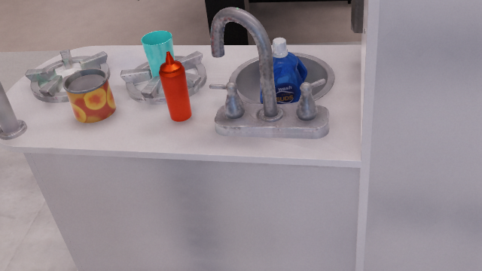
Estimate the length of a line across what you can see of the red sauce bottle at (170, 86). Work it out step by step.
True size ≈ 3.4 cm
Edges: (162, 89), (186, 83)
Apparent size = √((186 − 162)² + (89 − 83)²) = 25 px
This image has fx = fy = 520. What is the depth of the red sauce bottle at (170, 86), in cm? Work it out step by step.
Depth = focal length × true size / apparent size = 520 × 3.4 / 25 = 70.7 cm
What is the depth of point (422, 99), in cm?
58.2
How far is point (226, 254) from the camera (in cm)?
82.8
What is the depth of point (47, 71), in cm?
87.0
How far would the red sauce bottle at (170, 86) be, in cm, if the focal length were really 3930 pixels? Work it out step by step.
Depth = focal length × true size / apparent size = 3930 × 3.4 / 25 = 534.5 cm
